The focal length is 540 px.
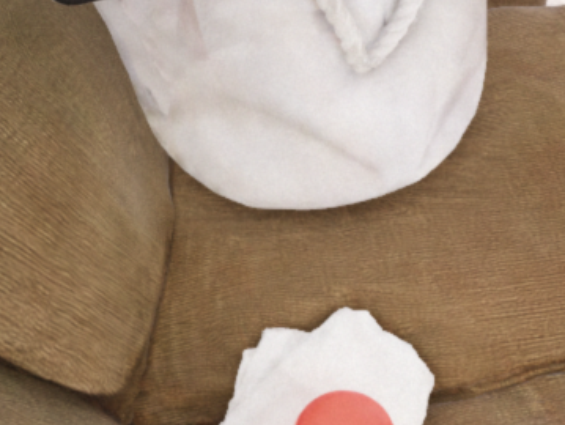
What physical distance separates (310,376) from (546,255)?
0.230 m

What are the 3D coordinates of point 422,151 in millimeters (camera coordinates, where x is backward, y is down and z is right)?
(-438, -52, 114)

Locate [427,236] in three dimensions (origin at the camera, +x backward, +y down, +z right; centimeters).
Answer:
(-45.6, 2.0, 12.5)

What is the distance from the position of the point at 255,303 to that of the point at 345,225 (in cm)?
10.7

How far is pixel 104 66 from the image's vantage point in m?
0.473

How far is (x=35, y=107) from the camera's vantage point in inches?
14.61

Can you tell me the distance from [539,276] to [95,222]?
1.207 ft

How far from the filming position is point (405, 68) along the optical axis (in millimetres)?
385

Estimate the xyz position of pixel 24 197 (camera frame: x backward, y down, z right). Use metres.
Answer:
(-0.347, -0.015, -0.178)

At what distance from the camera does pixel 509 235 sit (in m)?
0.447

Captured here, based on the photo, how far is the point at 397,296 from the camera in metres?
0.422

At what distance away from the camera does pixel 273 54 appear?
0.349 m

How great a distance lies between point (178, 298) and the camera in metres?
0.484

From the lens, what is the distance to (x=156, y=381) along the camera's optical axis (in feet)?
1.444

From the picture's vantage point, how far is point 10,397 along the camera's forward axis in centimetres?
31.3
